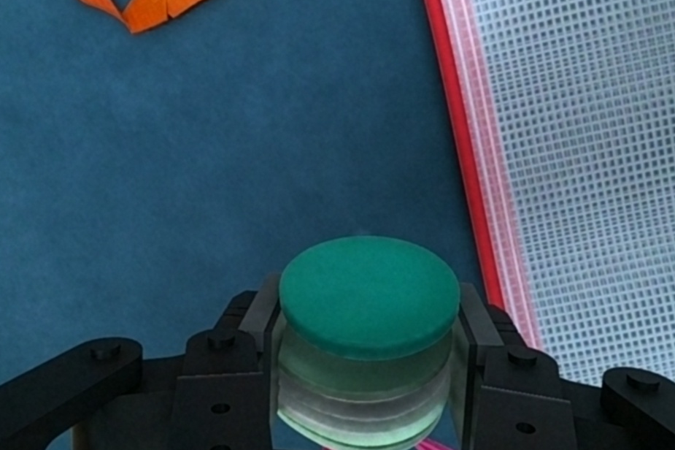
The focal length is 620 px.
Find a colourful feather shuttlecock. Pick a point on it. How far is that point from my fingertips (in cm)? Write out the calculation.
Where the fingertips would meet: pixel (367, 325), depth ≈ 14.9 cm
Colourful feather shuttlecock: pixel (361, 296), depth ≈ 12.5 cm
Ahead = object depth - fingertip depth = 12.5 - 14.9 = -2.4 cm
Right of the fingertips ≈ -0.2 cm
Down from the fingertips ≈ -1.2 cm
Distance = √(ahead² + right² + down²) = √((-2.4)² + (-0.2)² + (-1.2)²) = 2.7 cm
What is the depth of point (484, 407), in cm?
8.3
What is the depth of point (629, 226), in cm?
22.0
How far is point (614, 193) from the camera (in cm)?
21.8
